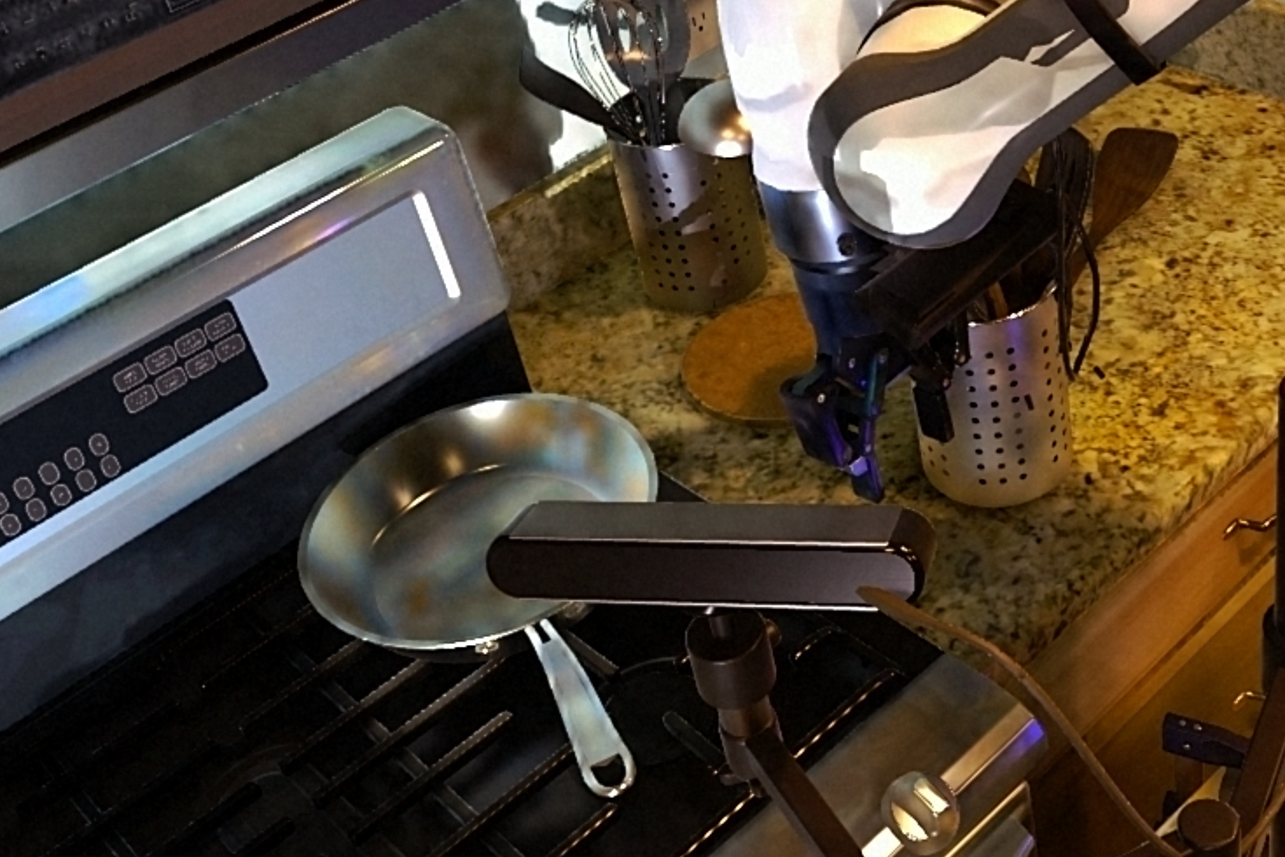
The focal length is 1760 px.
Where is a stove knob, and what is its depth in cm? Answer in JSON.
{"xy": [915, 801], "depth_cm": 109.0}
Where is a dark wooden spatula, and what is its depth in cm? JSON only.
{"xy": [1140, 151], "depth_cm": 166.7}
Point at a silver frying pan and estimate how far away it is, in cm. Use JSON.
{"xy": [418, 527], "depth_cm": 137.1}
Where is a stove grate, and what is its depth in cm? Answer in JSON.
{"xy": [474, 824], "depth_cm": 113.3}
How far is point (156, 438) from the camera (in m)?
1.254
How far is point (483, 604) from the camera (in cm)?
129.1
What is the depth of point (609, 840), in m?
1.164
